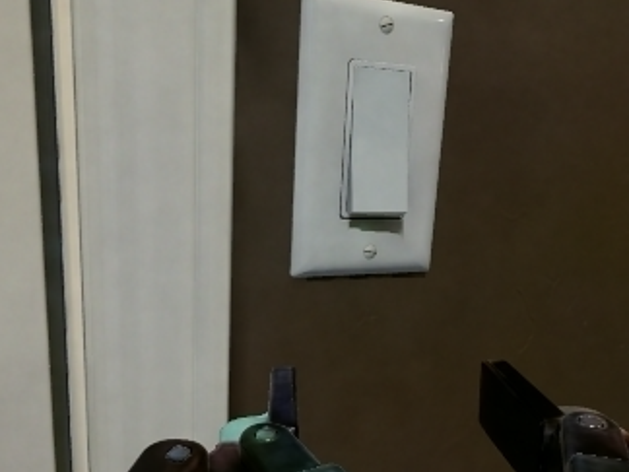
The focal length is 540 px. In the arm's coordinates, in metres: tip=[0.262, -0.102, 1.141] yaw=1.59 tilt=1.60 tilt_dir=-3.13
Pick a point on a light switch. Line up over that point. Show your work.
Light switch: pixel (383, 117)
Where the gripper would land: below the picture
Error right in the picture ≈ 0.010 m
Error up in the picture ≈ 0.085 m
Picture right, in the arm's axes = (cos(yaw), sin(yaw)) = (cos(1.59), sin(1.59)) = (-0.019, 1.000)
Picture up, in the arm's axes = (-sin(yaw), cos(yaw)) = (-1.000, -0.019)
Move = error right · picture right + error up · picture up = 0.010 · (-0.019, 1.000) + 0.085 · (-1.000, -0.019) = (-0.085, 0.008) m
Target = tip + move = (0.262, -0.102) + (-0.085, 0.008) = (0.177, -0.094) m
Distance to move = √((-0.085)² + 0.008²) = 0.085 m
Lined up already (within 0.02 m)? 0.085 ≥ 0.02, so no
